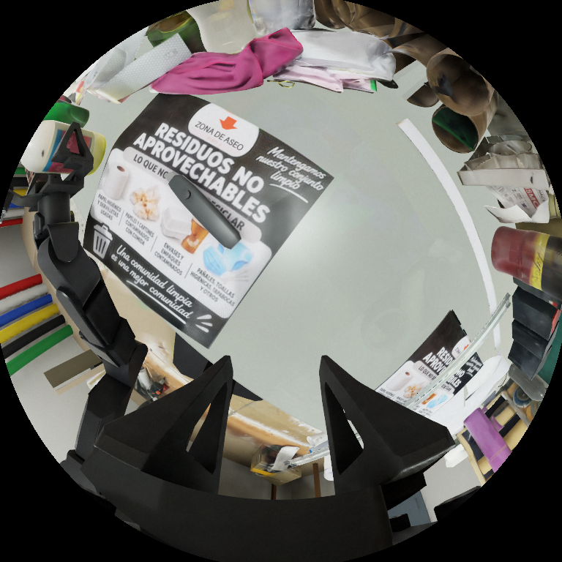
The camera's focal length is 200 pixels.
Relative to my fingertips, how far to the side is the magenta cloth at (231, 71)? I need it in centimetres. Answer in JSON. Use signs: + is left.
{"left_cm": 5.8}
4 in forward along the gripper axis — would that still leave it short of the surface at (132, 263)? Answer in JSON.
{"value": true}
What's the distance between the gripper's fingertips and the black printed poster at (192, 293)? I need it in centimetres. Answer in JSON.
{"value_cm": 20.1}
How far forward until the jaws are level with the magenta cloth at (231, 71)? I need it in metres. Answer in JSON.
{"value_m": 0.149}
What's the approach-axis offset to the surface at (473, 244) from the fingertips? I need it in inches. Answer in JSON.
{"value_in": 5.9}
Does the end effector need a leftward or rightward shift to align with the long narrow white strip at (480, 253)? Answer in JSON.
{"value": "right"}
